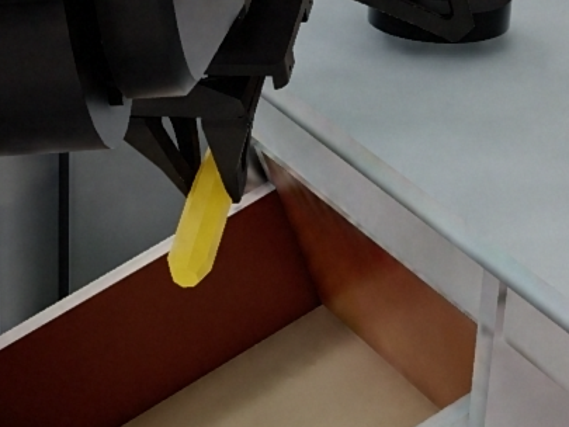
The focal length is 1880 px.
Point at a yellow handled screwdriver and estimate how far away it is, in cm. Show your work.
Pixel: (212, 211)
Edge pixels: (182, 212), (224, 226)
Span in the image = √((224 − 182)² + (226 − 212)²) = 44 px
Physical span ≈ 2.0 cm
Distance = focal length × physical span / span in the image = 1880 × 2.0 / 44 = 85.5 cm
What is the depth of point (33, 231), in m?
1.53
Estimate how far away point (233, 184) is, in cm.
83.5
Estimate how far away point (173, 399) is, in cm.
122.0
